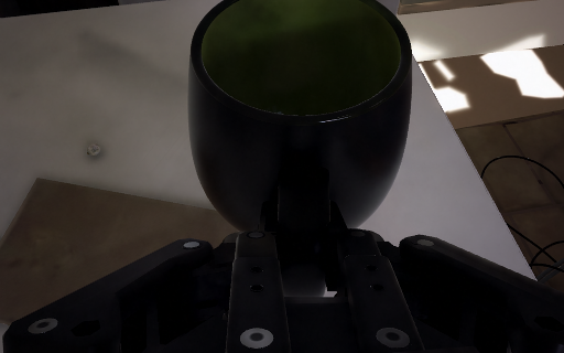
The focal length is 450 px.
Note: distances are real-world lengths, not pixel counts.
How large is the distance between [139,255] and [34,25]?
11.95 inches

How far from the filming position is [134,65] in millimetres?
426

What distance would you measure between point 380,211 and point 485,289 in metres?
0.219

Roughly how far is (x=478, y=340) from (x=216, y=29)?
15.6 cm

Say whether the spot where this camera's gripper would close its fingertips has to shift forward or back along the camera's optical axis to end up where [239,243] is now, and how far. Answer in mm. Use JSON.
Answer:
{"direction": "back", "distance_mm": 52}

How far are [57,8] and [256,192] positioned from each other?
1698mm

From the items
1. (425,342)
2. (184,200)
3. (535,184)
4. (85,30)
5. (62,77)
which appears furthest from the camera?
(535,184)

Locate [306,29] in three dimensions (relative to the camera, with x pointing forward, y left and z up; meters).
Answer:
(0.228, -0.012, 0.074)

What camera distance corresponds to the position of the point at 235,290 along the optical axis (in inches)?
3.96

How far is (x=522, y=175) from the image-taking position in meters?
1.277

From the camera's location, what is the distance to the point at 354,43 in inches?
8.79

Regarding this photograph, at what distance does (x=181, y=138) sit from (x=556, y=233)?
1.139m

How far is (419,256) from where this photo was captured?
0.419 feet

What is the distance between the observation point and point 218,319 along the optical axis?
0.103 meters

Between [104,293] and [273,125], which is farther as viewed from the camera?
[273,125]

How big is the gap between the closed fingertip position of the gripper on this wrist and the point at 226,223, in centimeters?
14.1

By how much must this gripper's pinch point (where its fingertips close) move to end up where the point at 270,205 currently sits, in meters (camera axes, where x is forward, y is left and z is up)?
(-0.012, 0.012, 0.009)

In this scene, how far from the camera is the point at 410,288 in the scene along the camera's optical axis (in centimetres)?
13.2

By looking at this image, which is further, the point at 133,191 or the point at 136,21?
the point at 136,21

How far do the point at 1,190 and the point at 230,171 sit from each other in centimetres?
25.2

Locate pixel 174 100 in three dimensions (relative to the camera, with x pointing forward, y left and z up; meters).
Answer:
(0.398, 0.095, 0.067)

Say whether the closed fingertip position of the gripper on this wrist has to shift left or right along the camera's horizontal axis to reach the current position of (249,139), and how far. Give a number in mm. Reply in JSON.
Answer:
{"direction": "left", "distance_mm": 19}

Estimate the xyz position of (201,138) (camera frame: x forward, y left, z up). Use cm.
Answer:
(18.4, 3.3, 1.6)

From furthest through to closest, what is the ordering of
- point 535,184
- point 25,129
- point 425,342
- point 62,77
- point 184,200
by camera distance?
point 535,184 → point 62,77 → point 25,129 → point 184,200 → point 425,342

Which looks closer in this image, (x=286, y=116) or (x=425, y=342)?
(x=425, y=342)

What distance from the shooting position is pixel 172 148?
1.201 ft

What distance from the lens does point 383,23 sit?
0.194 m
